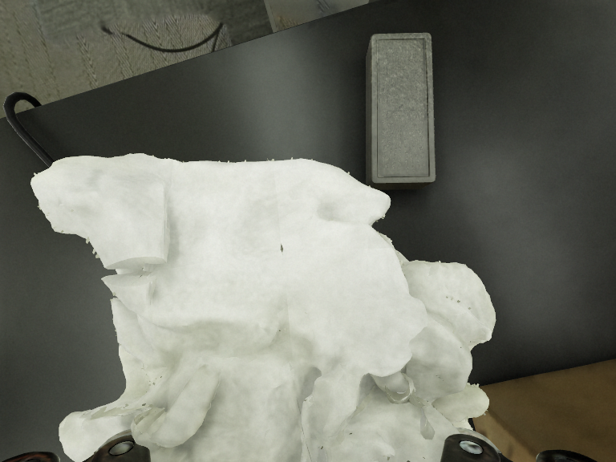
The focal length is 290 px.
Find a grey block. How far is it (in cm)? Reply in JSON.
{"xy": [408, 93], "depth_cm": 23.6}
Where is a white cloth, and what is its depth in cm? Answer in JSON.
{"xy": [297, 370], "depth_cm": 9.0}
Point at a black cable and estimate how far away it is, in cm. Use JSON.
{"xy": [26, 138], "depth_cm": 25.2}
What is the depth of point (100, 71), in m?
1.043
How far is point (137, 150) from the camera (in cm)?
26.9
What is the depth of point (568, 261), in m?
0.253
